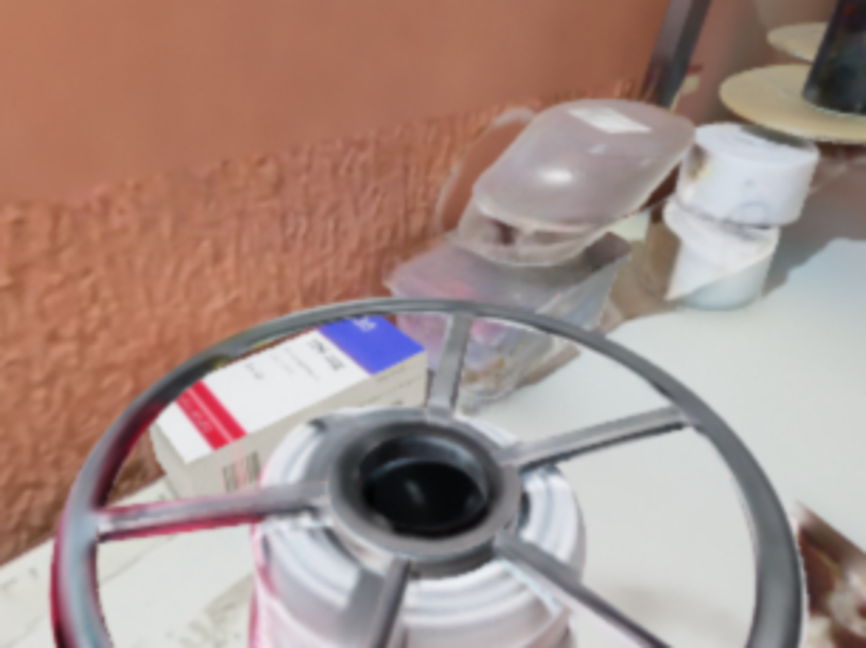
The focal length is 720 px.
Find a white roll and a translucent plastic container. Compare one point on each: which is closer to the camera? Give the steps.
White roll: pixel (683, 256), depth: about 38.0 cm
Translucent plastic container: pixel (575, 162), depth: about 28.7 cm
Depths: 28.7 < 38.0
Answer: translucent plastic container
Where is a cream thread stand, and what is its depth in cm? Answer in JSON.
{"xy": [785, 108], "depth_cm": 38.7}
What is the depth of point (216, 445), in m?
0.26
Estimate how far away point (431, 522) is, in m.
0.09
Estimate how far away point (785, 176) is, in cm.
36.7
